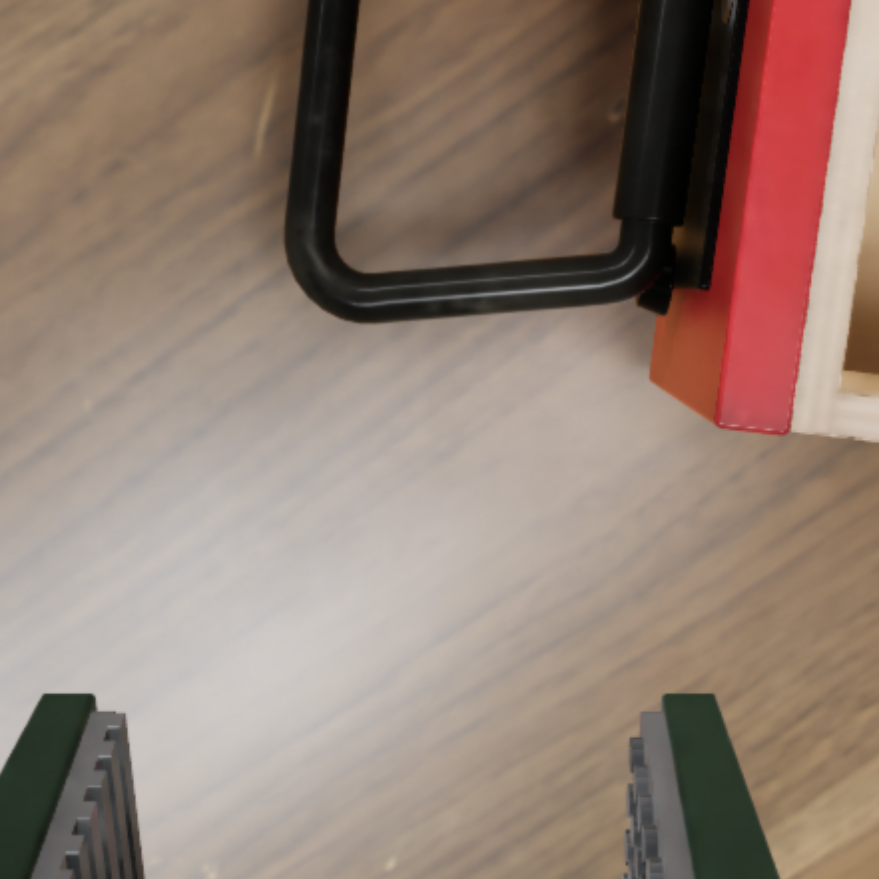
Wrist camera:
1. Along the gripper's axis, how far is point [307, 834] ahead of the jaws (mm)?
123 mm
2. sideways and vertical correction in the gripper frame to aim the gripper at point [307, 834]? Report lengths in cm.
left: 2.3 cm, down: 10.3 cm
